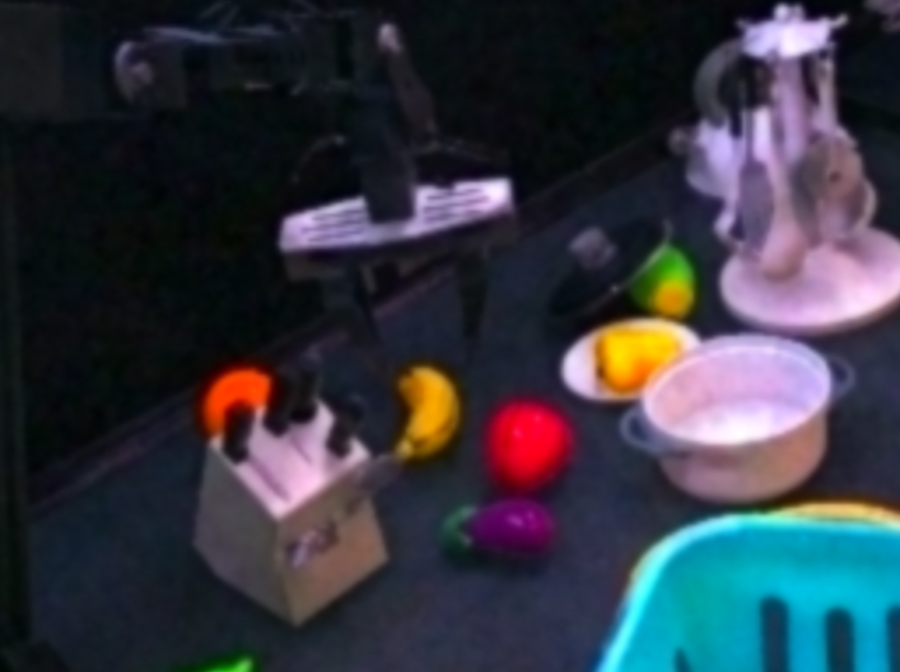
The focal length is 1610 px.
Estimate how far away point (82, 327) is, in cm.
111.5
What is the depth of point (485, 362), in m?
1.178
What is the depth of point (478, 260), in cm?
103.1
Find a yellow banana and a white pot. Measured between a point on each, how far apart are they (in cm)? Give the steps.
Yellow banana: at (428, 425), depth ≈ 108.3 cm
White pot: at (733, 432), depth ≈ 105.4 cm
Gap in the image plane ≈ 20.1 cm
Depth gap = 108.3 − 105.4 = 2.9 cm
Straight-line distance = √(gap in the image plane² + depth gap²) = √(20.1² + 2.9²) = 20.3 cm
